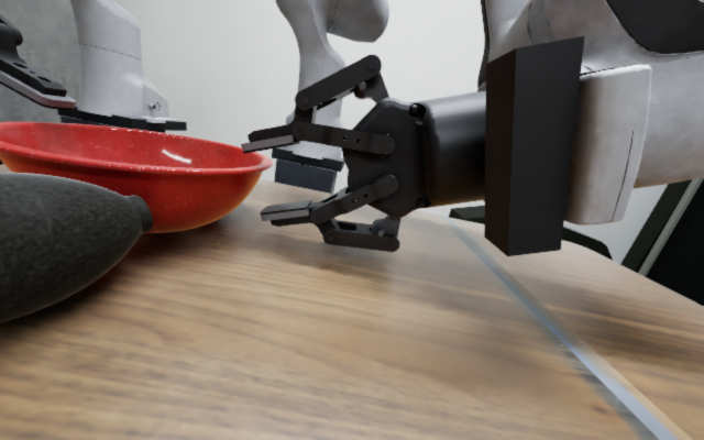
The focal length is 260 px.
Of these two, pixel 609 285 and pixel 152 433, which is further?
pixel 609 285

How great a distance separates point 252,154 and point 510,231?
22.1 centimetres

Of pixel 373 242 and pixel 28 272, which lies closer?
pixel 28 272

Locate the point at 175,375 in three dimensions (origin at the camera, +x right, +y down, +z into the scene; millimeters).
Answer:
(-63, 55, 92)

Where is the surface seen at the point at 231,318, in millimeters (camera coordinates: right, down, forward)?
(-57, 46, 122)

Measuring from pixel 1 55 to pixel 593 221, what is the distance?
36.2 centimetres

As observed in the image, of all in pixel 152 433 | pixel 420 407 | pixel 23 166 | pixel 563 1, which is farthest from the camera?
pixel 563 1

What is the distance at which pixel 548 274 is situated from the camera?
254 mm

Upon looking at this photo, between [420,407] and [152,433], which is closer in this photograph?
[152,433]

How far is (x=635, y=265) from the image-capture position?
1304 mm

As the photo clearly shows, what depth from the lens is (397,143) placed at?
17.6 cm

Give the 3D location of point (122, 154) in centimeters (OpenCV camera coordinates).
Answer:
(-20.3, -5.8, 22.9)

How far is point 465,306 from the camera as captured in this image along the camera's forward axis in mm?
171

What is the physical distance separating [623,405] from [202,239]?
0.826 ft

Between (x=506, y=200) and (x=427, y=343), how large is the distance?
0.264 feet

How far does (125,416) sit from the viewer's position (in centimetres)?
7.8

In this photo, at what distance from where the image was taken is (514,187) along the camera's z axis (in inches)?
4.60

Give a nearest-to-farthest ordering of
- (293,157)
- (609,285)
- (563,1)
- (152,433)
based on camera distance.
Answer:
1. (152,433)
2. (563,1)
3. (609,285)
4. (293,157)

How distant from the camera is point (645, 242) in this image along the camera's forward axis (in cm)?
128.2

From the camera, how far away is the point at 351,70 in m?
0.161

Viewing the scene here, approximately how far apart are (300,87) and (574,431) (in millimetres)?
660

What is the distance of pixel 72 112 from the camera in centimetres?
60.0

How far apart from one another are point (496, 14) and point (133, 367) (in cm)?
38.9
